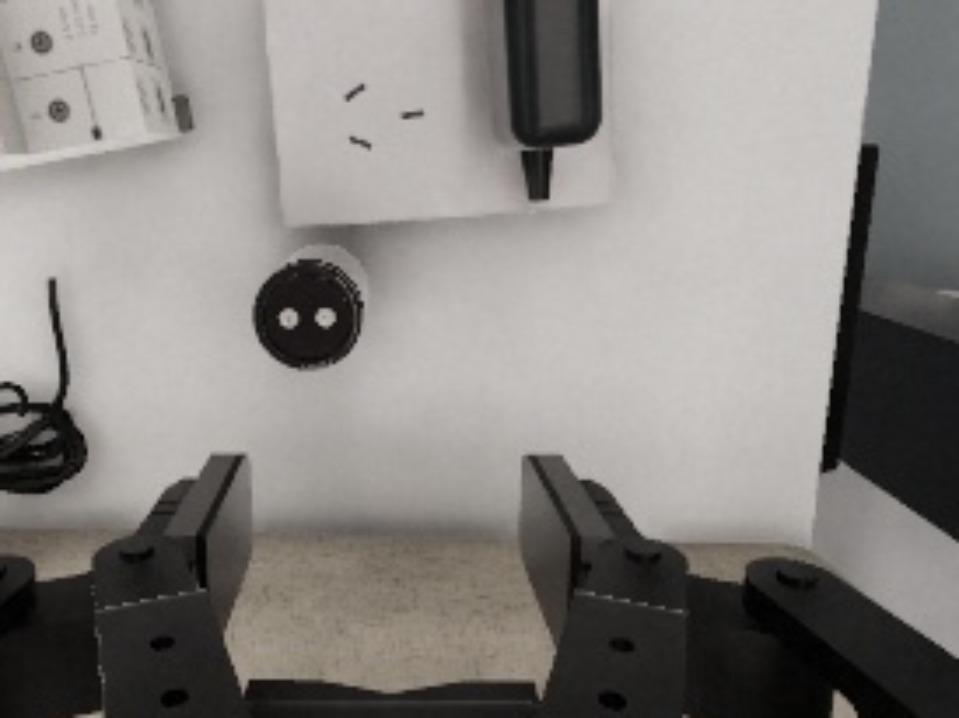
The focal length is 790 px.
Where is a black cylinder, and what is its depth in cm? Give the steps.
Position in the image: (292, 330)
Endpoints: (276, 271), (353, 348)
Size in pixels = sqrt((353 - 276)**2 + (348 - 271)**2) = 109 px
True size ~ 2.9 cm
Depth = focal length * true size / size in pixels = 790 * 2.9 / 109 = 21.0 cm
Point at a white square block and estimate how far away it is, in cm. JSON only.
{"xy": [449, 75], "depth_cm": 22.4}
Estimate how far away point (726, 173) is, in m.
0.249
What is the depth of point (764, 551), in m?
0.259
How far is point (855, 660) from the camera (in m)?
0.086
